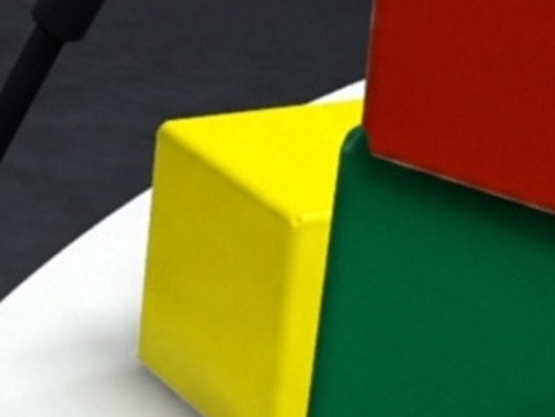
Checking the spot at pixel (235,279) against the spot at pixel (358,349), the one with less depth is the spot at pixel (358,349).
The spot at pixel (433,315) lies at roughly 7.9 inches from the camera.
The estimated depth of the spot at pixel (422,225) from the camera is 7.8 inches.
Checking the spot at pixel (409,36) against the spot at pixel (104,297), the one with less depth is the spot at pixel (409,36).
The depth of the spot at pixel (189,149) is 19.0 inches.
